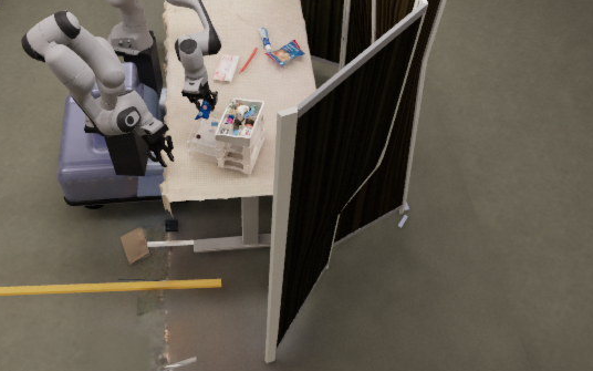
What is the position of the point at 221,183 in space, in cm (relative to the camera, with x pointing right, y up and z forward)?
(-31.8, 0.9, 254.7)

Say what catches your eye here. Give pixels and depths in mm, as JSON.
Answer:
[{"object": "pink wet wipes pack", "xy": [227, 64], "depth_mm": 2924}, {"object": "blue snack bag", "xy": [288, 53], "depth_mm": 2977}, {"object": "cardboard", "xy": [132, 248], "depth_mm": 3125}, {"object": "folding screen", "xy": [333, 137], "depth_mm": 1739}, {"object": "drawer organizer", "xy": [211, 142], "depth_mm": 2579}]

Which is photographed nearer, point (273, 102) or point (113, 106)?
point (113, 106)

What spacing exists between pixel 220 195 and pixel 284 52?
88.4 cm

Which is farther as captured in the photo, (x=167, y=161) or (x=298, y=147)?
(x=167, y=161)

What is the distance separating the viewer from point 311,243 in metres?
2.248

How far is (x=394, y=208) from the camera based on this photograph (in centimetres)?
328.5

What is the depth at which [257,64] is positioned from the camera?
9.755ft

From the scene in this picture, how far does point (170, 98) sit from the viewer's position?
110.69 inches

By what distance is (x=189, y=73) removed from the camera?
7.726 feet

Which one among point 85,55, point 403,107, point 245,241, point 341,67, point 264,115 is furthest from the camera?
point 341,67

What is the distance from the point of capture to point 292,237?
1984 mm

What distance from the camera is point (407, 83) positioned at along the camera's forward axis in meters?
2.353

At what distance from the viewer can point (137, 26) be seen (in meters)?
2.848

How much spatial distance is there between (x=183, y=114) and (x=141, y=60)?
46.3cm

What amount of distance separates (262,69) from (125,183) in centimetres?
90.2

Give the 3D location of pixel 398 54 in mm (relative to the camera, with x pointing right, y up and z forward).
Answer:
(299, 382, 1763)

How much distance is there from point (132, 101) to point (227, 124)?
38.8 centimetres
